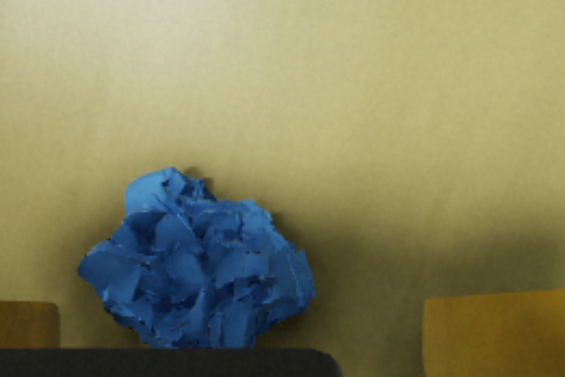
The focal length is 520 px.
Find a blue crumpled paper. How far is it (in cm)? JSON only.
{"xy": [178, 267], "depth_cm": 11.1}
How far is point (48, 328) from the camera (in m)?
0.10
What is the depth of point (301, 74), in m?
0.12
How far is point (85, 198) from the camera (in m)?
0.13
